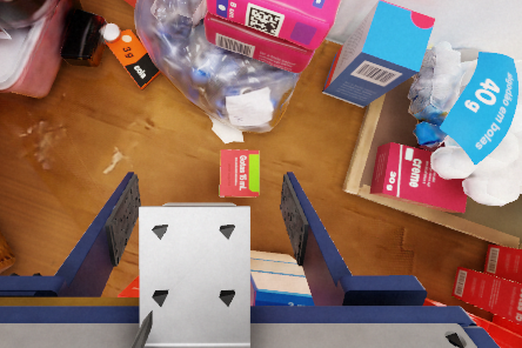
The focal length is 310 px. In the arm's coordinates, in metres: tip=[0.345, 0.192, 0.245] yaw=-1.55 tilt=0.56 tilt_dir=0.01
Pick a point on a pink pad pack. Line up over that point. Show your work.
Pink pad pack: at (236, 40)
Where the gripper would land: (214, 195)
Offset right in the image ~ 0.021 m
Offset up in the image ~ 0.124 m
Image right, in the arm's axes = (cos(yaw), sin(yaw)) = (cos(-1.55), sin(-1.55)) = (0.021, -1.000)
Image up, in the arm's axes = (-sin(yaw), cos(yaw)) = (1.000, 0.021)
Move = offset right * image right + offset up * image up = 0.021 * (0.021, -1.000) + 0.124 * (1.000, 0.021) = (0.124, -0.018) m
Target = tip + move = (0.345, 0.192) + (0.124, -0.018) = (0.469, 0.174) m
Length of the move = sqrt(0.124**2 + (-0.018)**2) = 0.125 m
Lined up already (within 0.02 m)? 0.125 >= 0.02, so no
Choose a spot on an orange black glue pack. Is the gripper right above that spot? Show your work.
Orange black glue pack: at (140, 66)
Where the gripper would land: (214, 195)
Offset right in the image ~ -0.085 m
Offset up in the image ~ 0.148 m
Image right, in the arm's axes = (cos(yaw), sin(yaw)) = (cos(-1.55), sin(-1.55)) = (0.021, -1.000)
Image up, in the arm's axes = (-sin(yaw), cos(yaw)) = (1.000, 0.021)
Move = offset right * image right + offset up * image up = -0.085 * (0.021, -1.000) + 0.148 * (1.000, 0.021) = (0.146, 0.088) m
Target = tip + move = (0.345, 0.192) + (0.146, 0.088) = (0.491, 0.280) m
Length of the move = sqrt(0.146**2 + 0.088**2) = 0.170 m
Lined up (within 0.02 m)? 0.170 >= 0.02, so no
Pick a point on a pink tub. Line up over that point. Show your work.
Pink tub: at (34, 86)
Where the gripper would land: (214, 195)
Offset right in the image ~ -0.186 m
Offset up in the image ~ 0.113 m
Image right, in the arm's axes = (cos(yaw), sin(yaw)) = (cos(-1.55), sin(-1.55)) = (0.021, -1.000)
Image up, in the arm's axes = (-sin(yaw), cos(yaw)) = (1.000, 0.021)
Move = offset right * image right + offset up * image up = -0.186 * (0.021, -1.000) + 0.113 * (1.000, 0.021) = (0.109, 0.188) m
Target = tip + move = (0.345, 0.192) + (0.109, 0.188) = (0.454, 0.380) m
Length of the move = sqrt(0.109**2 + 0.188**2) = 0.217 m
Lined up already (within 0.02 m)? 0.217 >= 0.02, so no
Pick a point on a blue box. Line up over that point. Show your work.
Blue box: at (370, 54)
Where the gripper would land: (214, 195)
Offset right in the image ~ 0.133 m
Offset up in the image ~ 0.116 m
Image right, in the arm's axes = (cos(yaw), sin(yaw)) = (cos(-1.55), sin(-1.55)) = (0.021, -1.000)
Image up, in the arm's axes = (-sin(yaw), cos(yaw)) = (1.000, 0.021)
Move = offset right * image right + offset up * image up = 0.133 * (0.021, -1.000) + 0.116 * (1.000, 0.021) = (0.119, -0.131) m
Target = tip + move = (0.345, 0.192) + (0.119, -0.131) = (0.464, 0.061) m
Length of the move = sqrt(0.119**2 + (-0.131)**2) = 0.177 m
Lined up already (within 0.02 m)? 0.177 >= 0.02, so no
